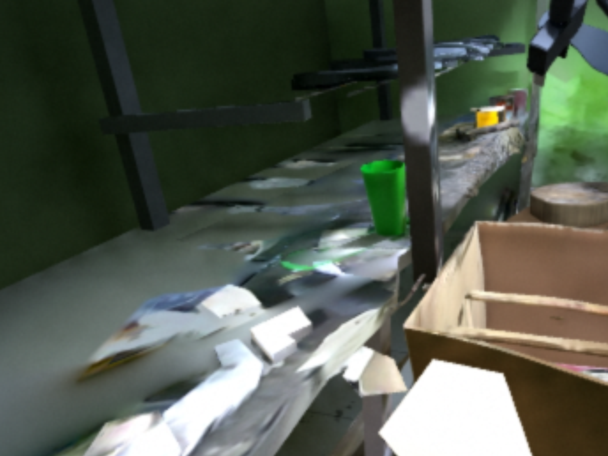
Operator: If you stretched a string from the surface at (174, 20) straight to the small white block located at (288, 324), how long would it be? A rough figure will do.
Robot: 105 centimetres
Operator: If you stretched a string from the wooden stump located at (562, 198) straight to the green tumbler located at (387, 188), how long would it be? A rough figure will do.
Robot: 60 centimetres
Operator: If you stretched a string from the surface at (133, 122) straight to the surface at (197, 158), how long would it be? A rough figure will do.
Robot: 50 centimetres
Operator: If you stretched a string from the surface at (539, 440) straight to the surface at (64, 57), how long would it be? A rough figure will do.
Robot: 108 centimetres
